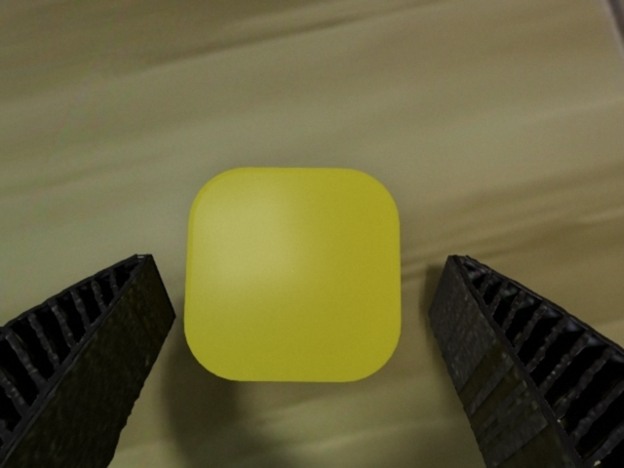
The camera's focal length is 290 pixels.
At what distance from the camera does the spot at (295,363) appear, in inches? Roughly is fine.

3 in.

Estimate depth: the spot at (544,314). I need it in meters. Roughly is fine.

Close to 0.06 m.

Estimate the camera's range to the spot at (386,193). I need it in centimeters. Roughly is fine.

8 cm from the camera.

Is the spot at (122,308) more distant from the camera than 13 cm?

Nope.

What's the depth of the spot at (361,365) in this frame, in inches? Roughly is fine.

I'd estimate 3 in.

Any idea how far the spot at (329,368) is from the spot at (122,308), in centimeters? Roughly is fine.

The distance is about 5 cm.

